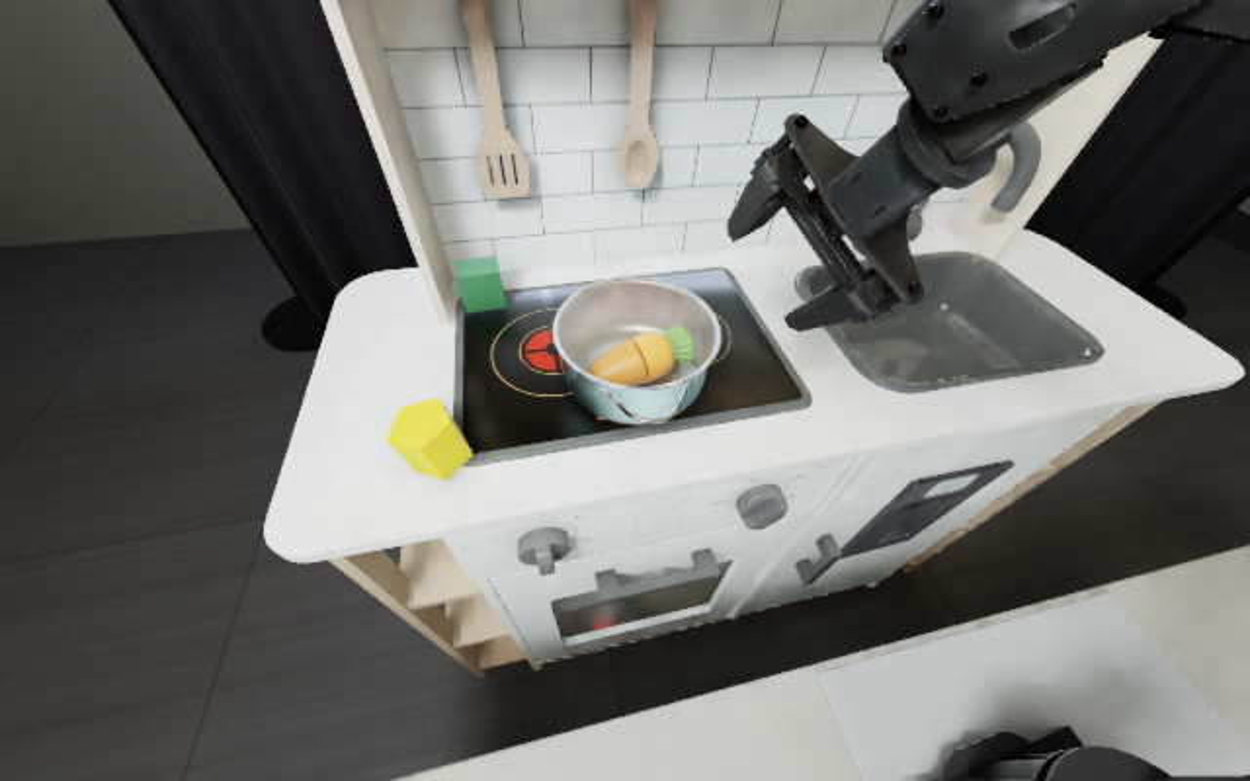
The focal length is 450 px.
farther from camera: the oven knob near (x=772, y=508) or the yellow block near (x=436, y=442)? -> The oven knob.
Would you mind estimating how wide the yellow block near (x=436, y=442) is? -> 55 millimetres.
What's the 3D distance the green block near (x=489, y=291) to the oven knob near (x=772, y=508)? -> 304 millimetres.
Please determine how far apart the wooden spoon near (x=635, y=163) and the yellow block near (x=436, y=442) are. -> 287 millimetres.
